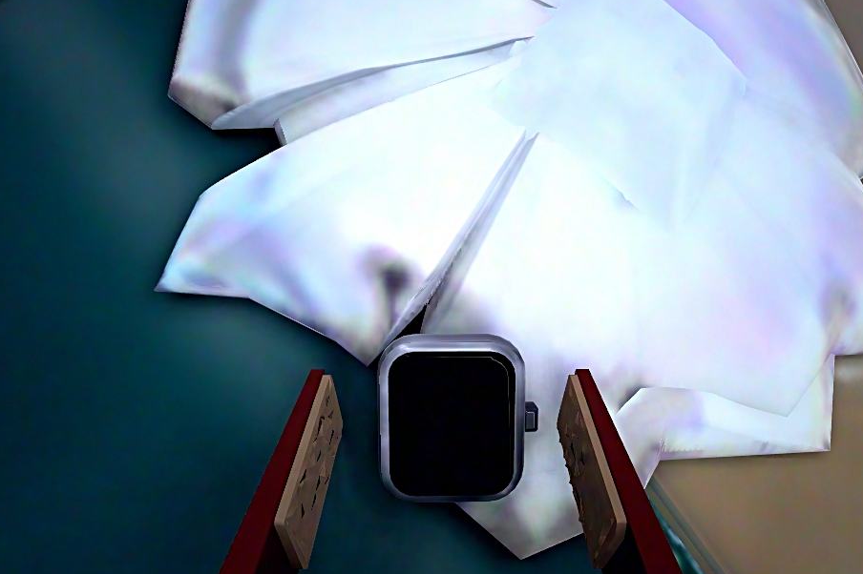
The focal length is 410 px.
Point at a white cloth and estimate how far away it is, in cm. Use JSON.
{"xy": [617, 94], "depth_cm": 12.2}
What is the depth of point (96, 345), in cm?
12.4
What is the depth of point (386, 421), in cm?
11.7
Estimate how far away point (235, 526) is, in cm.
12.2
